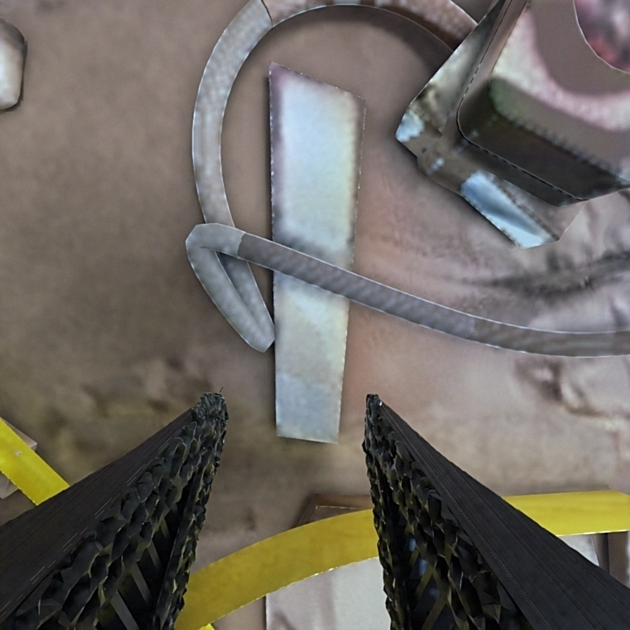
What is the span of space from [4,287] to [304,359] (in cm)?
12.3

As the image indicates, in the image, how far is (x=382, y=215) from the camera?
4.34 inches

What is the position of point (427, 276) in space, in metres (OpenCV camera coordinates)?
(0.046, -0.016, 0.114)

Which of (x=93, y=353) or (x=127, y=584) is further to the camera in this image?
(x=93, y=353)

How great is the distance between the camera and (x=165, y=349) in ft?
0.376

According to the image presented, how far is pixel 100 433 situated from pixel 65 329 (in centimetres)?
4.5

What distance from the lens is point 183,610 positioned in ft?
0.268

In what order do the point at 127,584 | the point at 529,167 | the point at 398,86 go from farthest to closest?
the point at 398,86 → the point at 529,167 → the point at 127,584

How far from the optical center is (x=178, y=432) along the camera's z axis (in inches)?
2.58

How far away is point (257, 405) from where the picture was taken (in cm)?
11.7

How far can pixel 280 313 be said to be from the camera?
10.5 centimetres

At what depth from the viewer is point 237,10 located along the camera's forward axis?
0.329ft

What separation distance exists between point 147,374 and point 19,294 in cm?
5.9

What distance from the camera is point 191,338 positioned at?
11.4 cm

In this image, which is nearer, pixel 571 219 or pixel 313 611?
pixel 571 219

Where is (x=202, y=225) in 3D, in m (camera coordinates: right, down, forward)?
(-0.037, -0.029, 0.091)

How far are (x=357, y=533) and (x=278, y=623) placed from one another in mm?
67
